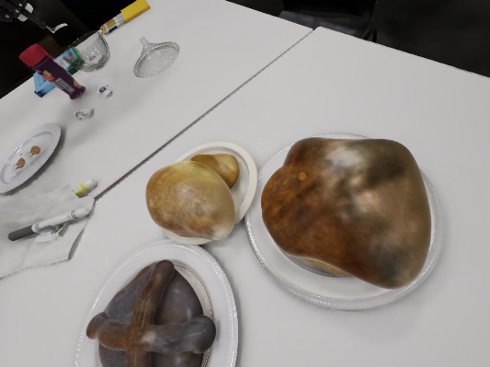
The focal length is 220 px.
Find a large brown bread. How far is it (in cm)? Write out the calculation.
Position in the image: (322, 198)
Opposite edges: (330, 265), (376, 138)
Apparent size = √((376 - 330)² + (265 - 138)²) = 135 px
Physical size ≈ 9.5 cm
Distance = focal length × physical size / apparent size = 220 × 9.5 / 135 = 15.5 cm
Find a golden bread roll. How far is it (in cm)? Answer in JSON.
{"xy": [192, 192], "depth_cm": 20.8}
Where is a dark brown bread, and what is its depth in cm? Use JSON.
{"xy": [160, 316], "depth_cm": 20.9}
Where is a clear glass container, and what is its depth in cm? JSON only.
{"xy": [158, 54], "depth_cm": 49.1}
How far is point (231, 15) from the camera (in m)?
0.53
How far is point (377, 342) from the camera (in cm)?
17.5
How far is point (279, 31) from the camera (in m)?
0.43
